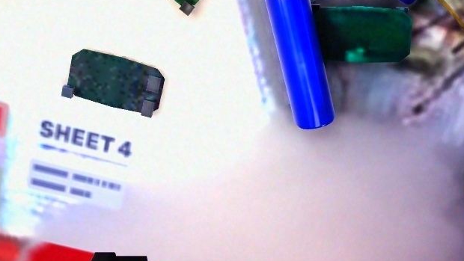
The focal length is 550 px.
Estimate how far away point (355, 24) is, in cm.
23.7
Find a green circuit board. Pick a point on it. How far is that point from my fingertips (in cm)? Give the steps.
Where the fingertips would meet: pixel (312, 242), depth: about 14.5 cm
Green circuit board: pixel (99, 82), depth: about 25.5 cm
Ahead = object depth - fingertip depth = 25.5 - 14.5 = 11.0 cm
Right of the fingertips: about -9.2 cm
Down from the fingertips: about -4.8 cm
Straight-line distance = sqrt(ahead^2 + right^2 + down^2) = sqrt(11.0^2 + (-9.2)^2 + (-4.8)^2) = 15.1 cm
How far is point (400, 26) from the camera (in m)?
0.234
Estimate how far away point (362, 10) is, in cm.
23.5
